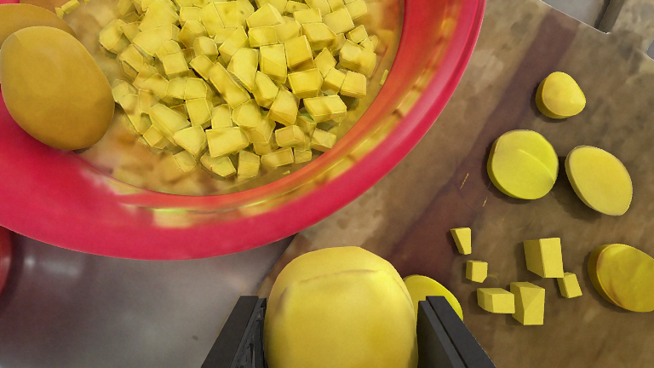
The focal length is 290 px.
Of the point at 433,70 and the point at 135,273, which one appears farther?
the point at 135,273

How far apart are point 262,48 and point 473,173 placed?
193 mm

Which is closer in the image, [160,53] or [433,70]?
[433,70]

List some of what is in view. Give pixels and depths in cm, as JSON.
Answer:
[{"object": "yellow potato slice", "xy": [604, 177], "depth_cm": 22.4}, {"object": "potato chunk", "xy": [531, 308], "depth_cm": 21.3}, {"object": "peeled yellow potato", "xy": [54, 91], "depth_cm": 18.1}, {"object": "red plastic bowl", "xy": [33, 207], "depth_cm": 15.8}]

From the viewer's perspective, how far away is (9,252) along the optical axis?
26.9 centimetres

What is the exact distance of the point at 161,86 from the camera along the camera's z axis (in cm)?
20.0

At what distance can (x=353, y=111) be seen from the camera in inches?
8.58

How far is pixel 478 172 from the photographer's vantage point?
24.4 cm

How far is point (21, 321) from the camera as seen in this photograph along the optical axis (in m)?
0.26

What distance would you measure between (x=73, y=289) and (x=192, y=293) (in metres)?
0.11

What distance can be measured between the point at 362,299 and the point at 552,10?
1.071 feet

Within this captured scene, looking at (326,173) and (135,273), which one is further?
(135,273)

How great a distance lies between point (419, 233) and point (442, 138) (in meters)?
0.08

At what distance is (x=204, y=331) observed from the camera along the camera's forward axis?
256 millimetres

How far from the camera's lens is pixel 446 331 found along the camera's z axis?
85mm

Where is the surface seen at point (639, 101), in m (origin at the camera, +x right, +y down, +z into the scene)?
(0.270, -0.071, 0.249)

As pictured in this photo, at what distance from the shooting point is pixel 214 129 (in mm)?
195

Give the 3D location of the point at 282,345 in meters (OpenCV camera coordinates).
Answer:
(-0.013, 0.047, 0.084)
